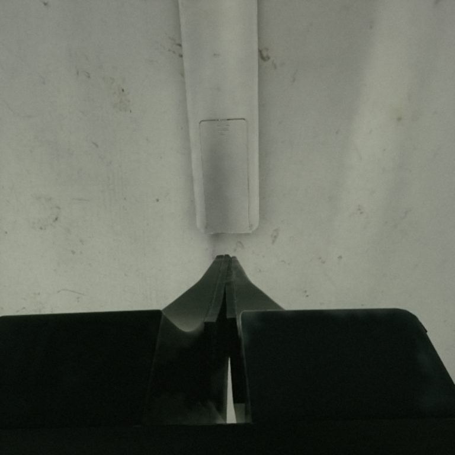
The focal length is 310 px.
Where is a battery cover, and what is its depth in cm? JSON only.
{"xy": [231, 197], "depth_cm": 17.0}
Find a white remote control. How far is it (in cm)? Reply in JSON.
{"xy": [224, 93], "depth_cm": 15.2}
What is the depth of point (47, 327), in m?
0.04
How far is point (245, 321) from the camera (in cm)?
3.5
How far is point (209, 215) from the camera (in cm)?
17.5
